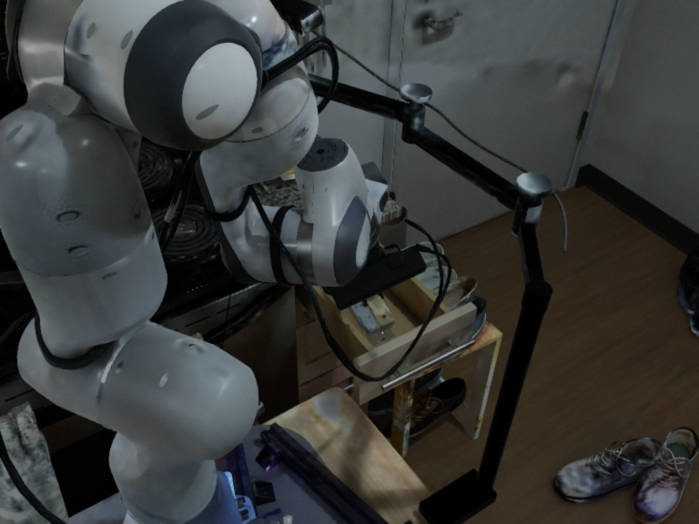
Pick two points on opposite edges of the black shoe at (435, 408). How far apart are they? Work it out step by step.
True span ≈ 8.5 cm
Edge pixels: (425, 393), (442, 417)
Apparent span = √((442 − 425)² + (417 − 393)²) = 29 px
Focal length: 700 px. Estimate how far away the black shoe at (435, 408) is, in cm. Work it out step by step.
Depth = focal length × true span / apparent span = 700 × 8.5 / 29 = 205.2 cm
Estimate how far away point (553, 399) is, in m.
2.12
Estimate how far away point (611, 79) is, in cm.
265.3
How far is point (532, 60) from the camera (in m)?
2.36
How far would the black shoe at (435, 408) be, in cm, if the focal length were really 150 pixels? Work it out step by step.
Depth = focal length × true span / apparent span = 150 × 8.5 / 29 = 44.0 cm
